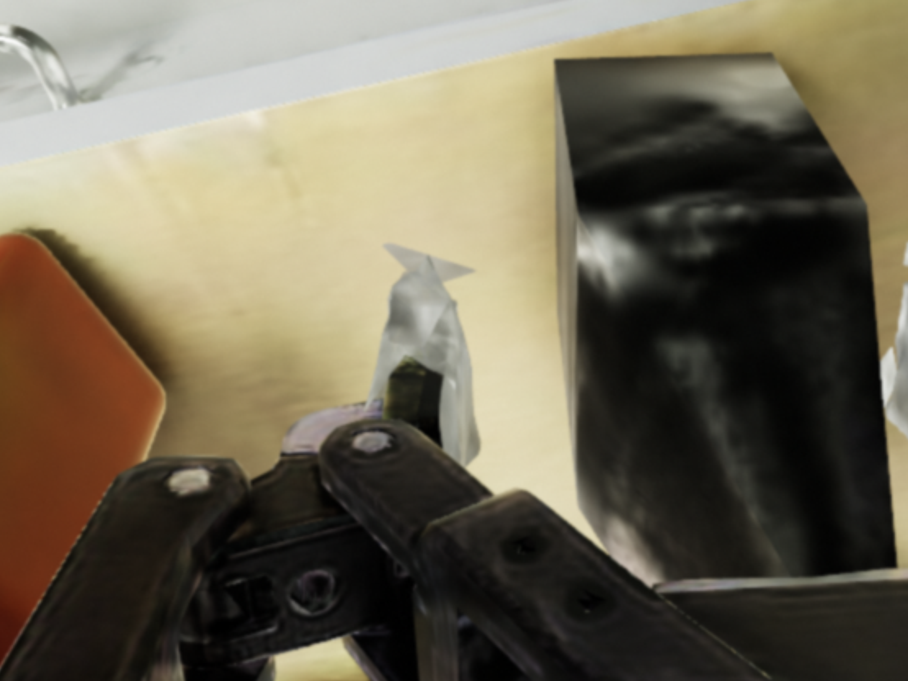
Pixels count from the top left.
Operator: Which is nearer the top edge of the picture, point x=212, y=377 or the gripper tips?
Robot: The gripper tips are closer to the top edge than point x=212, y=377.
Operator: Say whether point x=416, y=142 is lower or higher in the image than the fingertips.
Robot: Point x=416, y=142 is higher in the image.
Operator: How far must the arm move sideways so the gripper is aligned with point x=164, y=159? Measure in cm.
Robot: Compared with the fingertips, point x=164, y=159 sits off to the side by 9.6 centimetres to the left.
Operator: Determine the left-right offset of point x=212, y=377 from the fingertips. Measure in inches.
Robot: Seen from the wrist camera, point x=212, y=377 is offset from the fingertips by 3.8 inches to the left.
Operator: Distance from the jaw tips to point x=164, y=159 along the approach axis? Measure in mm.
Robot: Depth-wise, along the approach, point x=164, y=159 lies in front of the fingers by 58 millimetres.
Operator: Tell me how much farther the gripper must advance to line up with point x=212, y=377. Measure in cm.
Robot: Depth-wise, along the approach, point x=212, y=377 lies in front of the fingers by 6.9 centimetres.
